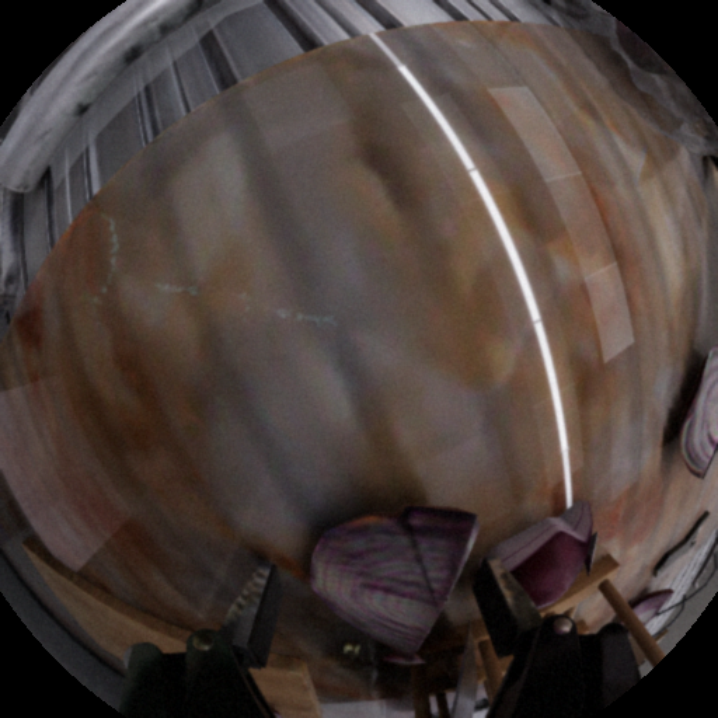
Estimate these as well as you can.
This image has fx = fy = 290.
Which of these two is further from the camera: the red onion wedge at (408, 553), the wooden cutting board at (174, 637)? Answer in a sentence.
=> Of the red onion wedge at (408, 553) and the wooden cutting board at (174, 637), the one sitting further away is the wooden cutting board.
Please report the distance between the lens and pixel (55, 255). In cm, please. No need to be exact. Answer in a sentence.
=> Pixel (55, 255) sits 9 centimeters from the camera.
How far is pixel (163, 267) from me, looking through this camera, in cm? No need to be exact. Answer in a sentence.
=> In camera coordinates, pixel (163, 267) has a depth of 9 centimeters.
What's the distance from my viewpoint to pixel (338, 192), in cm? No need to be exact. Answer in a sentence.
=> The distance from the camera to pixel (338, 192) is 9 centimeters.
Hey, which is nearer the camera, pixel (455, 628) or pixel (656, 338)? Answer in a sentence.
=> Measured from the camera, the closer of pixel (455, 628) and pixel (656, 338) is pixel (656, 338).
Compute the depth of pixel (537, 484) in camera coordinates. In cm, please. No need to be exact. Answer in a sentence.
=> The photo places pixel (537, 484) at a depth of 10 centimeters.
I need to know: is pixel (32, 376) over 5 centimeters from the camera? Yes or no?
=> yes
